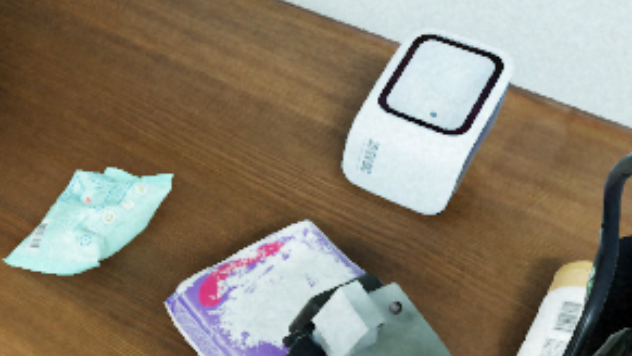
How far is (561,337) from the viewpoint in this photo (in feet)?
1.757

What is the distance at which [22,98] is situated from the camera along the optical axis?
2.362 ft

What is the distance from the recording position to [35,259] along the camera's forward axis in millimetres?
569

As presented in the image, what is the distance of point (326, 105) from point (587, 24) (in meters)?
0.218

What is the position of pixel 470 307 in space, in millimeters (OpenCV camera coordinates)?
(107, 93, 596)

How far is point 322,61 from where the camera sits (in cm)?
79.6

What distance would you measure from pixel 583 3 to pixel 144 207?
1.289 feet

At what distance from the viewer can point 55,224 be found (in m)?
0.572

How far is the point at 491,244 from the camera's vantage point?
0.643 m

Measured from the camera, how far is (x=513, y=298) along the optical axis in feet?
1.989

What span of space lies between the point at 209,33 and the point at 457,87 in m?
0.262

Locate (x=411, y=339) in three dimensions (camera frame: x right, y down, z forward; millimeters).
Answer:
(38, 66, 337)

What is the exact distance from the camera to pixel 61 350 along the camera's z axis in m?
0.529

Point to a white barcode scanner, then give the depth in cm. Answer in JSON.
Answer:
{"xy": [422, 131], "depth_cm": 63.8}
